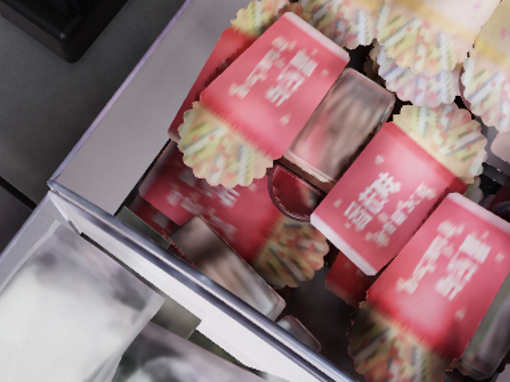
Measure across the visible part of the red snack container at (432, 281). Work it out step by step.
Physical size: about 5.5 cm
Edges: (383, 271), (477, 326)
Size in the image = sqrt((477 - 383)^2 + (326 - 271)^2) = 109 px
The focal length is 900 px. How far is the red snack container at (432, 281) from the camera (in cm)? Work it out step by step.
Depth = focal length * physical size / size in the image = 900 * 5.5 / 109 = 45.4 cm
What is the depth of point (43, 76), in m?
1.13
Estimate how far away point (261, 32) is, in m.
0.54
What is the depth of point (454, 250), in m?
0.48
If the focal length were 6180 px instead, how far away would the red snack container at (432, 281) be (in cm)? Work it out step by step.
Depth = focal length * physical size / size in the image = 6180 * 5.5 / 109 = 311.8 cm
